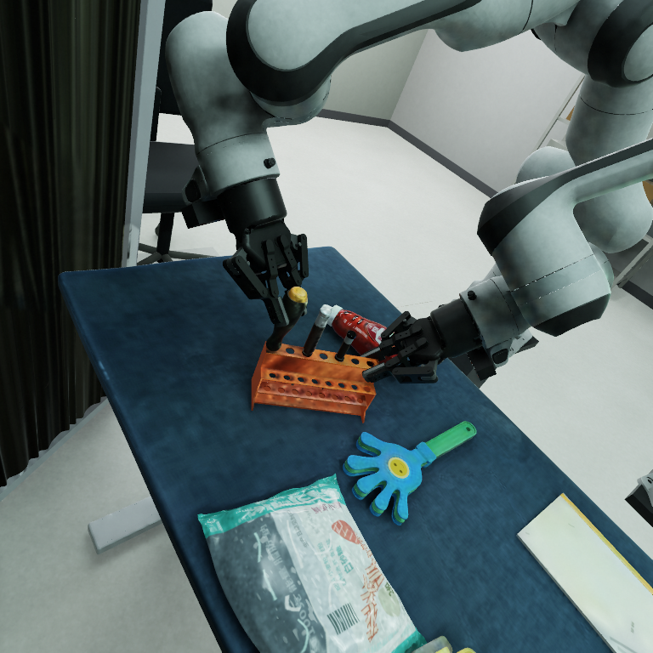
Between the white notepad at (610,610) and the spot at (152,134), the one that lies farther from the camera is the spot at (152,134).
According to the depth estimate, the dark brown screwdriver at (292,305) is 21.1 inches from the camera.
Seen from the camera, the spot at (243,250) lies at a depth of 20.0 inches.
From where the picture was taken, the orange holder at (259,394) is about 25.4 inches away.
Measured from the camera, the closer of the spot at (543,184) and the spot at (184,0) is the spot at (543,184).
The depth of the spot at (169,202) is 56.9 inches.
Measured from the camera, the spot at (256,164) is 19.1 inches away.
